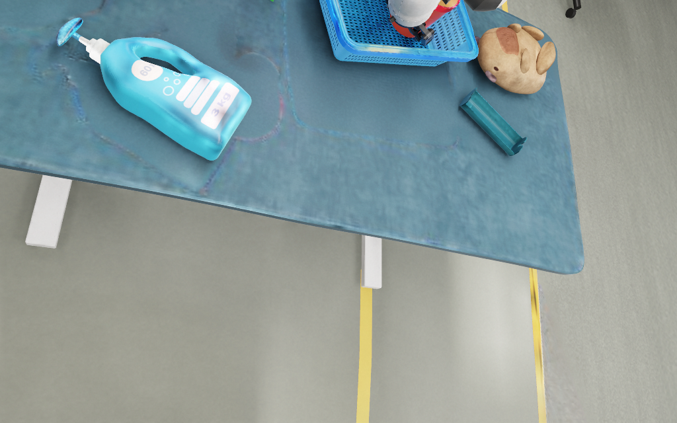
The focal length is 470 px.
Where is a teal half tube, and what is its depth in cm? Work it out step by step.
Location: (493, 122)
Edge pixels: (466, 95), (521, 149)
Span in the image = √((521 − 466)² + (149 − 95)²) = 77 px
Actual span ≈ 17.8 cm
Distance = focal length × actual span / span in the image = 470 × 17.8 / 77 = 108.6 cm
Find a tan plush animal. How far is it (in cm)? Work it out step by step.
Location: (502, 57)
Edge pixels: (512, 23), (521, 93)
Span in the image = √((521 − 512)² + (93 − 23)²) = 71 px
Actual span ≈ 16.7 cm
Distance = focal length × actual span / span in the image = 470 × 16.7 / 71 = 110.5 cm
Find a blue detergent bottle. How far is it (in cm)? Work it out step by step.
Location: (199, 111)
Edge pixels: (148, 122), (191, 55)
Span in the image = √((191 − 148)² + (122 − 55)²) = 80 px
Actual span ≈ 13.0 cm
Distance = focal length × actual span / span in the image = 470 × 13.0 / 80 = 76.4 cm
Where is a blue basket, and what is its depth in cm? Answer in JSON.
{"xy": [434, 57], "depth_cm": 96.4}
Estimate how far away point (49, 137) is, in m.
0.684
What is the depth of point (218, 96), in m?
0.740
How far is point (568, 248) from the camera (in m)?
1.125
